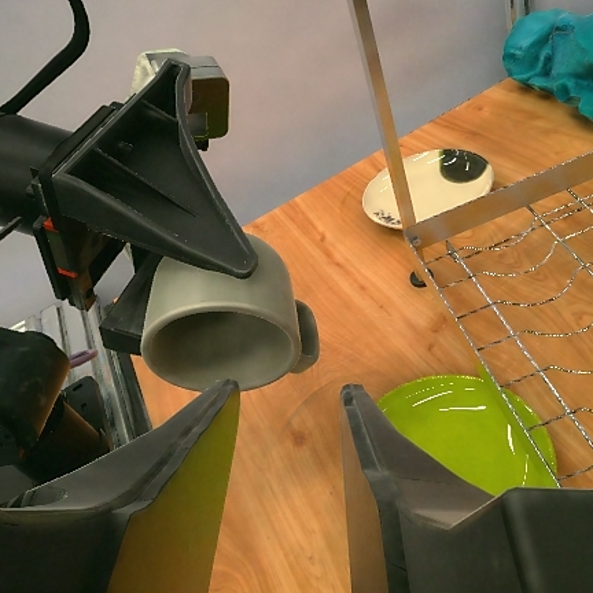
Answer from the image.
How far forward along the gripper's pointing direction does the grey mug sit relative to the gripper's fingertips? About 8.7 cm
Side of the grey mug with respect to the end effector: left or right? Left
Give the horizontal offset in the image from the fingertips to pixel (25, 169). 13.0 cm to the left
